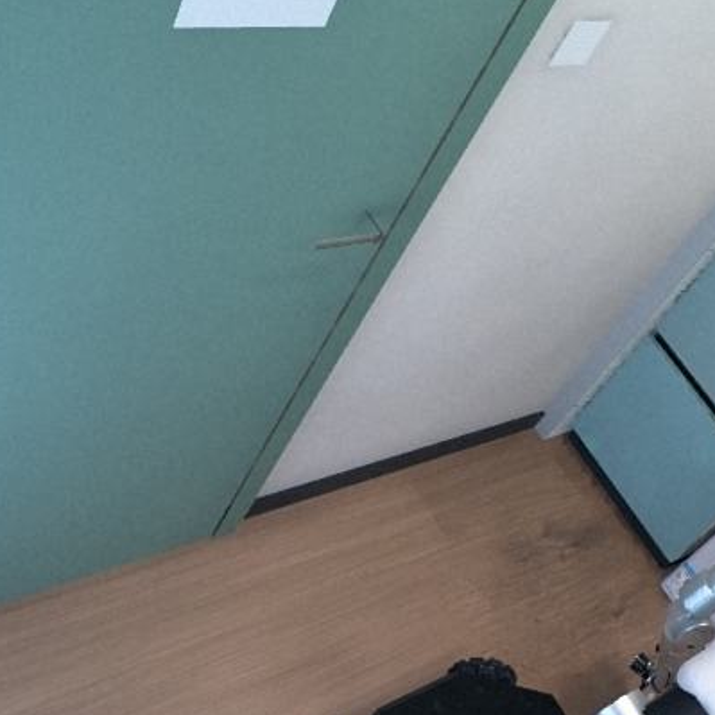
Question: Tell me the distance from the camera to the point at (432, 457). Reply in plain English.
Answer: Depth: 3.00 m.

Question: What depth would a depth sensor at the camera report for the point at (703, 551)? Reply in plain English.
Answer: Roughly 2.90 m.

Question: What is the distance between the camera and the point at (301, 266)? Reply in plain English.
Answer: About 1.90 m from the camera.

Question: between the point at (330, 552) and the point at (626, 515) which is further from camera
Reply in plain English.
Answer: The farther one is the point at (626, 515).

Question: Please tell me the depth of the point at (606, 577) as seen from the camera. Reply in plain English.
Answer: About 2.99 m.

Question: Along the viewing direction, how far away is the point at (156, 525)? Reply in plain English.
Answer: 2.40 m, roughly.

Question: how far between the point at (301, 266) and the point at (626, 515)
Reply in plain English.
Answer: Around 1.58 m.

